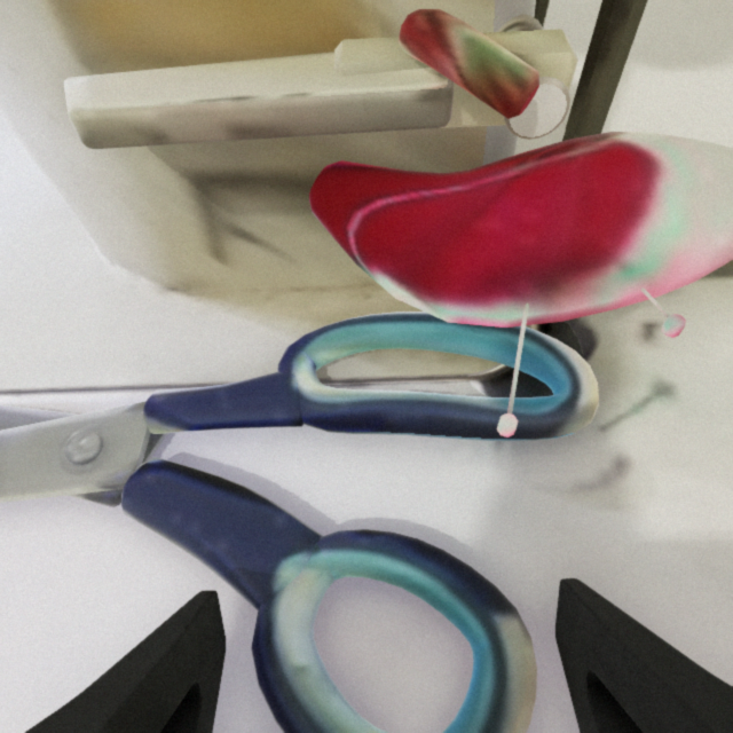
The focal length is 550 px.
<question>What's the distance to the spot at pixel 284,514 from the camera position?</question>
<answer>11.7 cm</answer>
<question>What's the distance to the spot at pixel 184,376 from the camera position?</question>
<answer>15.1 cm</answer>
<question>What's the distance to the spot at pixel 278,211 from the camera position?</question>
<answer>14.7 cm</answer>
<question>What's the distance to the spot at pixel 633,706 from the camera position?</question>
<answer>7.3 cm</answer>
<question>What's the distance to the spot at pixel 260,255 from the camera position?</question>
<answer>15.9 cm</answer>
